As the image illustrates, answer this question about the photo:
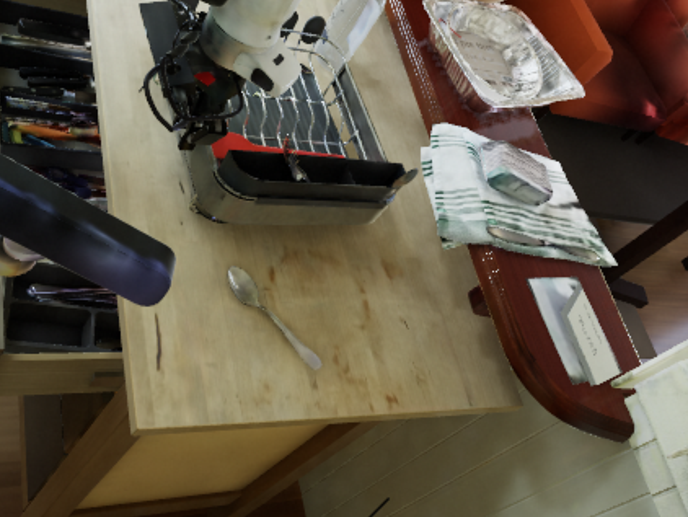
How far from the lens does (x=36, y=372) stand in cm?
107.9

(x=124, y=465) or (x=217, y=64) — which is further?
(x=124, y=465)

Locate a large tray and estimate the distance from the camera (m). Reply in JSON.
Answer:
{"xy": [556, 72], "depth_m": 1.545}

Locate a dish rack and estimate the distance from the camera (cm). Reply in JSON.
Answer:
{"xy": [352, 105], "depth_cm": 135.4}

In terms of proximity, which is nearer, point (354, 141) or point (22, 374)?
point (22, 374)

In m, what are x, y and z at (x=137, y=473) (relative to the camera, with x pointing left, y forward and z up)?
(0.379, 1.476, -0.398)

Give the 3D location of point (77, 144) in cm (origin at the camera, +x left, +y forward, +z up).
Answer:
(45.4, 136.5, 19.7)

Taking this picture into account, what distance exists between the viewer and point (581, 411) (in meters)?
1.139

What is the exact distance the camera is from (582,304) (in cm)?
126.1

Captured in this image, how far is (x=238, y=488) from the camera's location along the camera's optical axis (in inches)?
68.88

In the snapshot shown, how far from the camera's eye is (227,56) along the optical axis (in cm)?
93.5

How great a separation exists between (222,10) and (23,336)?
0.572 metres

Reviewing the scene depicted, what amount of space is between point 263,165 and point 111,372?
36.5cm

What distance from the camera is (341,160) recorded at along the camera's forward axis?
1.171m

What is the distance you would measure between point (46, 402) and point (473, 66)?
103.3cm

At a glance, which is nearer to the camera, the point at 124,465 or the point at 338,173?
the point at 338,173

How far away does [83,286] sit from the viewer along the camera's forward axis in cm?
122.3

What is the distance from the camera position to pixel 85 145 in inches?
54.00

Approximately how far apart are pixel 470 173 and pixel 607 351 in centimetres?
37.0

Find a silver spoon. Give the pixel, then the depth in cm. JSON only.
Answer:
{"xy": [246, 297], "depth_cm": 114.1}
